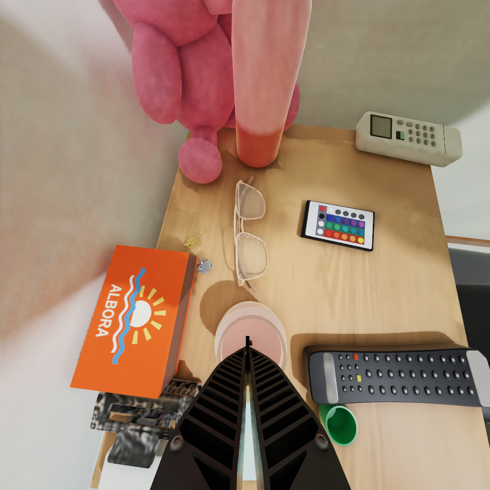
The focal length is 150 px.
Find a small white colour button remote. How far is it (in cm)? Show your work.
Position in the image: (318, 227)
Edges: (303, 219), (374, 232)
Span in the image = √((374 − 303)² + (232 − 219)²) = 72 px
True span ≈ 9.3 cm
Distance from the camera = focal length × true span / span in the image = 150 × 9.3 / 72 = 19.4 cm
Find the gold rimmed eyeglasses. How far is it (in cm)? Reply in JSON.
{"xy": [253, 261], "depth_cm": 18.0}
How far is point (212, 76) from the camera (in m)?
0.16
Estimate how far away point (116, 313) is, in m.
0.14
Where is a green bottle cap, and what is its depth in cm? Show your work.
Position in the image: (343, 428)
Edges: (325, 429), (353, 414)
Span in the image = √((353 − 325)² + (429 − 414)²) = 32 px
True span ≈ 3.0 cm
Distance from the camera = focal length × true span / span in the image = 150 × 3.0 / 32 = 14.1 cm
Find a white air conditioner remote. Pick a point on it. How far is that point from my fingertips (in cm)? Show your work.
Where the fingertips would meet: pixel (247, 368), depth ≈ 8.8 cm
White air conditioner remote: pixel (375, 135), depth ≈ 21.4 cm
Forward = object depth − fingertip depth = 21.4 − 8.8 = 12.6 cm
Right of the fingertips ≈ 18.8 cm
Down from the fingertips ≈ -23.3 cm
Total distance = √(forward² + right² + down²) = √(12.6² + 18.8² + (-23.3)²) = 32.5 cm
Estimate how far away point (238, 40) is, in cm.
11.3
